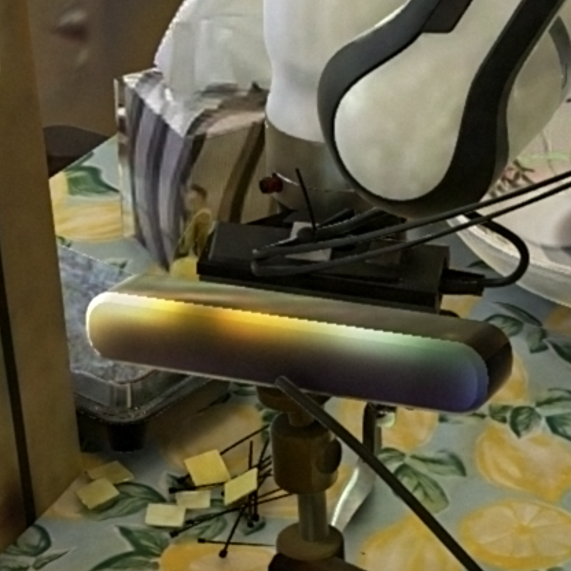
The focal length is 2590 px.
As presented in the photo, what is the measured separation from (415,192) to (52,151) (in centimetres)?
139.7

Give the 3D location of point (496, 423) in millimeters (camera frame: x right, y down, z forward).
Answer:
(140, 92, 1719)

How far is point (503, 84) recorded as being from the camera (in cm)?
127.1

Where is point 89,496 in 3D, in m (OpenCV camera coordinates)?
(-0.124, 0.134, 1.640)

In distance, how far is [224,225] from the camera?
4.684 feet

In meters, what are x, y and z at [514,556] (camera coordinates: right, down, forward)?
(0.142, 0.168, 1.594)

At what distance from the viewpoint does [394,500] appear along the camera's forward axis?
1638 millimetres

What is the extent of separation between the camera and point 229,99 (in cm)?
185.6

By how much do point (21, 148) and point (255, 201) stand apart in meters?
0.34

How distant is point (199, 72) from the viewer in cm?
186.7

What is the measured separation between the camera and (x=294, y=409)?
3.414ft

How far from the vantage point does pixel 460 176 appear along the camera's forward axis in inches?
50.94

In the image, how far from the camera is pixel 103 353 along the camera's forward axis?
1.06 meters

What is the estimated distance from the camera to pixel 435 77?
1.28 m
